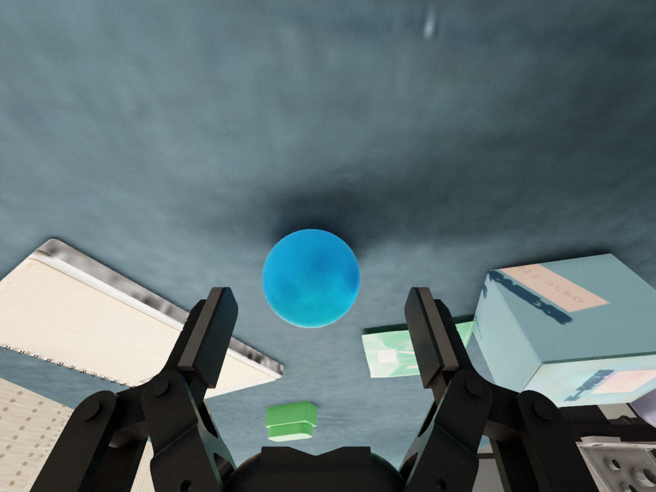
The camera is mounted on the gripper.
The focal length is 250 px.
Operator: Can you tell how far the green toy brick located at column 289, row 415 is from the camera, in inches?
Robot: 13.1
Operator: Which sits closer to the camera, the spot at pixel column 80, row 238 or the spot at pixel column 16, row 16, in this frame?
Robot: spot at pixel column 16, row 16
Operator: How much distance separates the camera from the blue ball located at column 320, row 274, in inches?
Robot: 4.2
